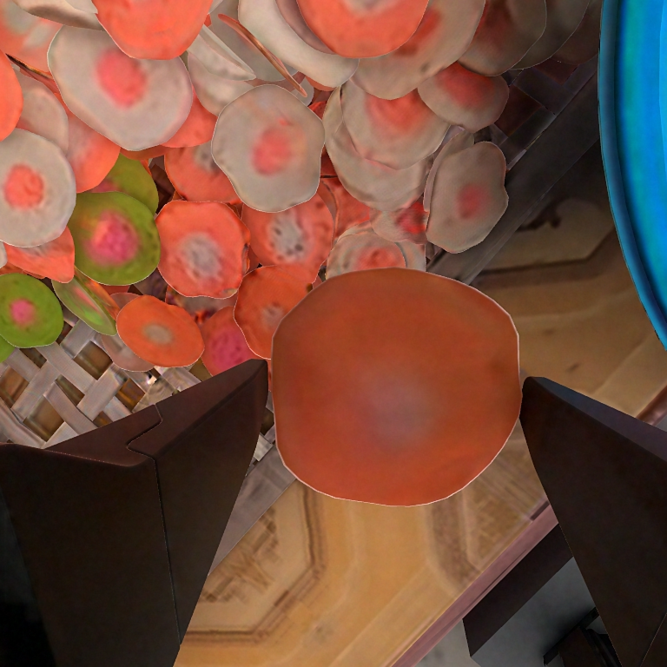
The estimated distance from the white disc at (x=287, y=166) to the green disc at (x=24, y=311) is 25 cm.
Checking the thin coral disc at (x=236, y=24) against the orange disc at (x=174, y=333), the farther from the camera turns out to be the orange disc.
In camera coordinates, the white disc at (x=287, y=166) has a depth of 27 cm.
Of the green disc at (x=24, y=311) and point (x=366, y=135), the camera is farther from the green disc at (x=24, y=311).
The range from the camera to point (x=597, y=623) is 33 cm.
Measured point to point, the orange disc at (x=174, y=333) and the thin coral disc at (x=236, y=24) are 20 cm apart.
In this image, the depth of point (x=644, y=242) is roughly 16 cm.
